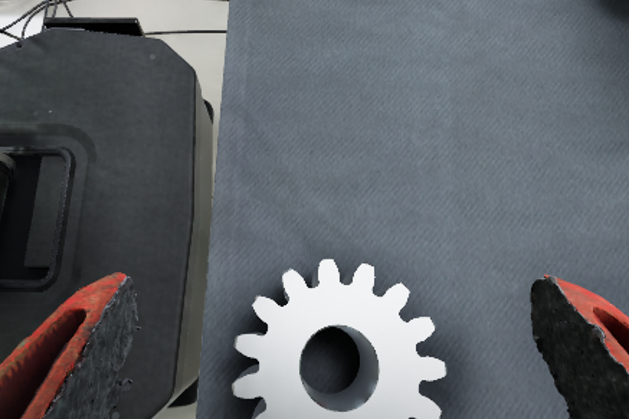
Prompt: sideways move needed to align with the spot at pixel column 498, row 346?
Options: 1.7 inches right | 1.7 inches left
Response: 1.7 inches right

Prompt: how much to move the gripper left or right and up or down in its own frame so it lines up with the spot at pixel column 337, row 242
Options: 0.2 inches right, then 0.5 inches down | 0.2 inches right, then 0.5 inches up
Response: 0.2 inches right, then 0.5 inches down

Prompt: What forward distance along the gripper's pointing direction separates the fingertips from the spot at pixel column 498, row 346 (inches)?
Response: 0.8 inches

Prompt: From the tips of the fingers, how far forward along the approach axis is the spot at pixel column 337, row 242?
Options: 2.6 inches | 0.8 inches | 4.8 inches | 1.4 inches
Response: 1.4 inches

